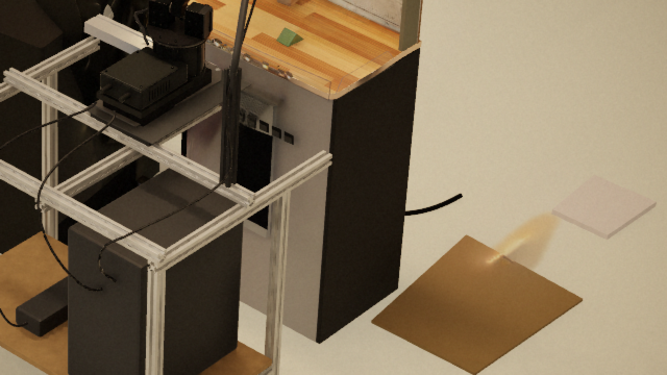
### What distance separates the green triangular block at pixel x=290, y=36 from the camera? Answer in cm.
439 cm

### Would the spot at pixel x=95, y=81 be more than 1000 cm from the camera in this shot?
No

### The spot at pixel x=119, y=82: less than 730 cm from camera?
Yes

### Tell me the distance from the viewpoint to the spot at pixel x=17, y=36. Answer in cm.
446 cm

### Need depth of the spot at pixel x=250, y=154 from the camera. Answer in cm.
446 cm

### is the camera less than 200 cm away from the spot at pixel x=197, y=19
No

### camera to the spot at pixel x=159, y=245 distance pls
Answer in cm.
399 cm

